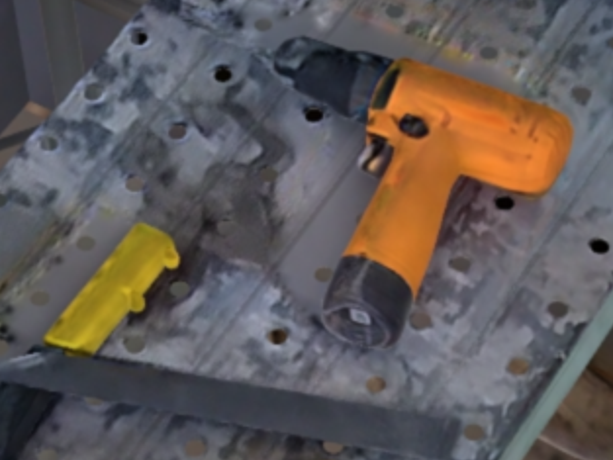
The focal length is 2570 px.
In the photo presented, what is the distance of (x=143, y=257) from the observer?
5.211 feet

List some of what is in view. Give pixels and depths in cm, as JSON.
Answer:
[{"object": "grey flat metal strip", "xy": [153, 388], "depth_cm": 152.9}, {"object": "orange cordless drill", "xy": [420, 136], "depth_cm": 161.2}]

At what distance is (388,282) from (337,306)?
0.034m

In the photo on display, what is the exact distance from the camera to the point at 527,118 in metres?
1.602

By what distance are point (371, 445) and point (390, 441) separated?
12 mm

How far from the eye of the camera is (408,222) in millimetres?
1571

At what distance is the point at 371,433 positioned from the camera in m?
1.523

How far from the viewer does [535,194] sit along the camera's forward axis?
1612mm

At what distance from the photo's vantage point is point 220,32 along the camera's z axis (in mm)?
1692

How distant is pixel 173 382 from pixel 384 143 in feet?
0.710

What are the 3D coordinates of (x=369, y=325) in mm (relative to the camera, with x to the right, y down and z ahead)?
(38, 57, 1542)

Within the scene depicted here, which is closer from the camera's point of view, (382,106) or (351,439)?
(351,439)

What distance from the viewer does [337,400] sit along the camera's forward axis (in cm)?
153.4

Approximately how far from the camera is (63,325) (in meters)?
1.555

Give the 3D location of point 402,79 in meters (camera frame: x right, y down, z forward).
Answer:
(0.061, -0.095, 1.630)

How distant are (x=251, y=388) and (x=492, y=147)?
8.61 inches

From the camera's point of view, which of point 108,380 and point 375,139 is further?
point 375,139
